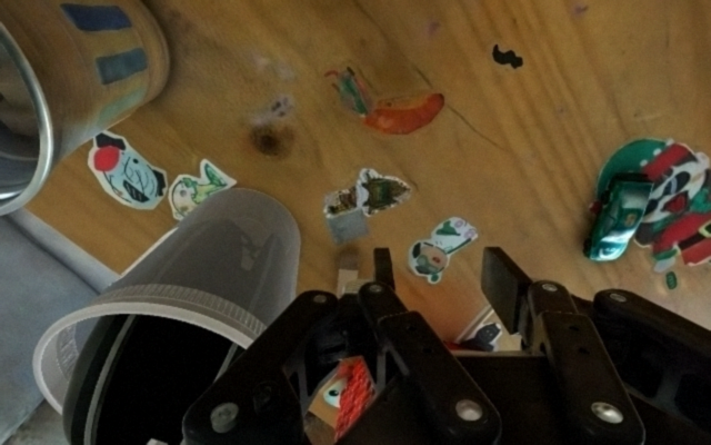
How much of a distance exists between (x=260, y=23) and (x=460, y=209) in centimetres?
18.3

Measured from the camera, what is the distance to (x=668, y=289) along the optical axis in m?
0.311

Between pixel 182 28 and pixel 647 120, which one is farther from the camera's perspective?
pixel 647 120

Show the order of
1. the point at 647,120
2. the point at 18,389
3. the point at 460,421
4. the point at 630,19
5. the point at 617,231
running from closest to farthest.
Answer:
the point at 460,421 → the point at 630,19 → the point at 647,120 → the point at 617,231 → the point at 18,389

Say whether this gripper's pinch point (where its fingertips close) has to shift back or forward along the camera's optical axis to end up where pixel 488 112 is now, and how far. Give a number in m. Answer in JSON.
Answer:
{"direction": "forward", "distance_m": 0.068}

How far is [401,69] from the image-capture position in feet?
0.735

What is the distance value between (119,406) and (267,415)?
17.6 cm

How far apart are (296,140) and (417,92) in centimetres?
8.6

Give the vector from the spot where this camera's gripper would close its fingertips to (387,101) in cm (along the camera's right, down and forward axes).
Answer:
(-1.6, -9.7, 6.5)

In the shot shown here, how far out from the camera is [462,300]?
1.054ft

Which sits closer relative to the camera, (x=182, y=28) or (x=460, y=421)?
(x=460, y=421)

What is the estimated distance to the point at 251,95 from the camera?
23.3 cm

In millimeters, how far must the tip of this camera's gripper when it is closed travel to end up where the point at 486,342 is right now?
221

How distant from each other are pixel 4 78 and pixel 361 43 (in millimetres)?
173

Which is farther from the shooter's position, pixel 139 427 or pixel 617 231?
pixel 617 231

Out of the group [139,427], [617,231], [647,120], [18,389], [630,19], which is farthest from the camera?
[18,389]

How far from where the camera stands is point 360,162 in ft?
0.840

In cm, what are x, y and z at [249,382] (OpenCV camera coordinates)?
(-2.4, 3.6, 8.1)

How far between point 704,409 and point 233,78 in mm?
257

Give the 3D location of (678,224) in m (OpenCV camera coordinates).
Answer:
(0.247, 0.001, 0.277)

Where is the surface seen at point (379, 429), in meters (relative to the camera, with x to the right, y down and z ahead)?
(0.005, 0.041, 0.072)

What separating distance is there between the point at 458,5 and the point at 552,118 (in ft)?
0.313

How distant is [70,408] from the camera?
15.4 cm

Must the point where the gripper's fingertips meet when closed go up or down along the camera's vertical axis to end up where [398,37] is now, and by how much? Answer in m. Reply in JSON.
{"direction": "up", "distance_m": 0.129}

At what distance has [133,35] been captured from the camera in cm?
18.1

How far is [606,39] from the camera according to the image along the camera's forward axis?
0.701 feet

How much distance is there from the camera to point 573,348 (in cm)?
8.4
